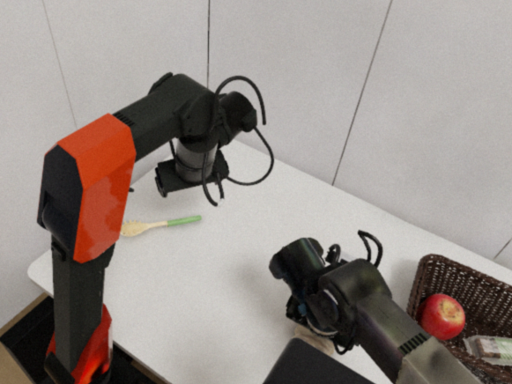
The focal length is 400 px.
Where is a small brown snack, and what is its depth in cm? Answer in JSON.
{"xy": [493, 355], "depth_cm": 70.0}
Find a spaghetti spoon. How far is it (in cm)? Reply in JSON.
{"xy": [129, 231], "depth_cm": 86.0}
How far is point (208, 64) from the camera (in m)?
1.033
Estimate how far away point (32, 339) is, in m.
0.864
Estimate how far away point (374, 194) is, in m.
0.981
